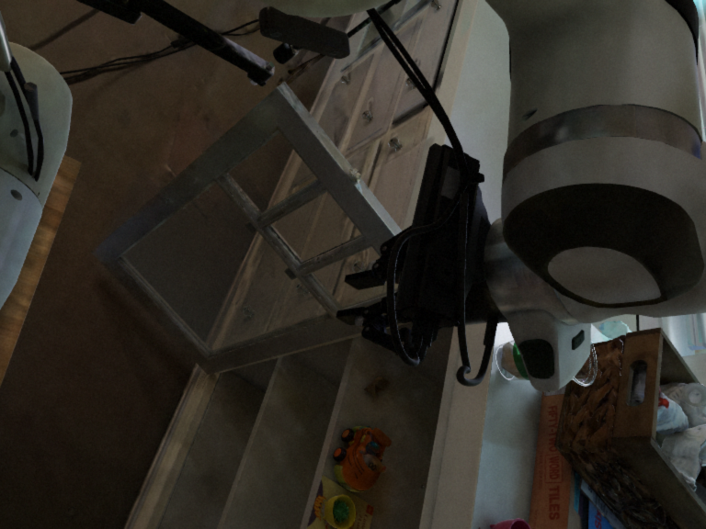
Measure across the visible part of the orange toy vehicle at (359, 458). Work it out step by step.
True size ≈ 12.3 cm
Edges: (353, 491), (366, 426)
Size in pixels = √((366 − 353)² + (491 − 426)²) = 66 px
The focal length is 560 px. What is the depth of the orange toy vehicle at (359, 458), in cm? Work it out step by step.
Depth = focal length × true size ÷ size in pixels = 560 × 12.3 ÷ 66 = 104.4 cm
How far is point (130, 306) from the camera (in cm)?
166.6
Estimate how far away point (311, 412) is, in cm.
145.3
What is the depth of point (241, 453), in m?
1.634
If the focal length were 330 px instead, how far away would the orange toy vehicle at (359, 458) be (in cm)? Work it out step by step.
Depth = focal length × true size ÷ size in pixels = 330 × 12.3 ÷ 66 = 61.5 cm
